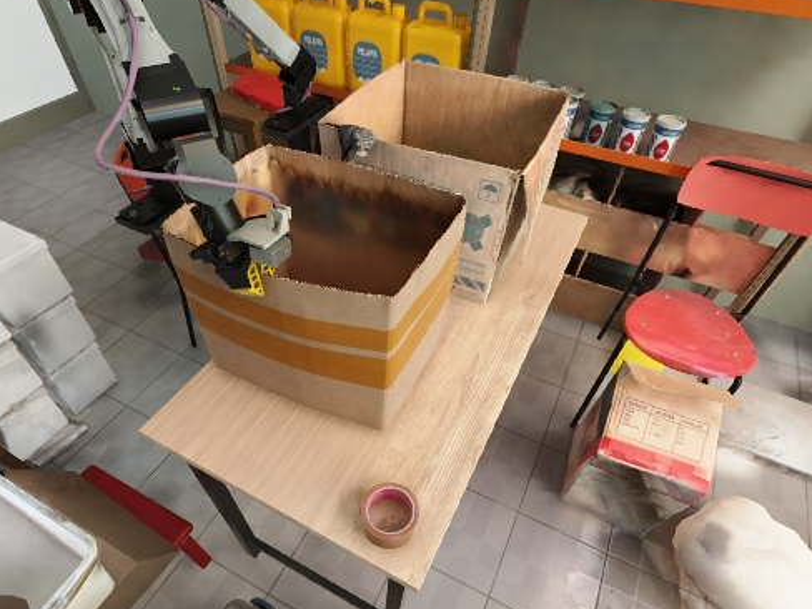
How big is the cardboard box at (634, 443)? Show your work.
True size: about 42.7 cm
Edges: (582, 422), (711, 475)
Apparent size = sqrt((711 - 582)^2 + (475 - 422)^2) = 139 px
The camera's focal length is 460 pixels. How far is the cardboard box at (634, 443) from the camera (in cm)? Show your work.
Distance from the camera = focal length * true size / apparent size = 460 * 42.7 / 139 = 141.3 cm
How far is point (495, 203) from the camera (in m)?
0.92
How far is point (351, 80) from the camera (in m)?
1.84
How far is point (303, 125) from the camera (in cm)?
117.8
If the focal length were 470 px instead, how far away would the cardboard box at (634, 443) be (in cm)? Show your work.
Distance from the camera = focal length * true size / apparent size = 470 * 42.7 / 139 = 144.4 cm
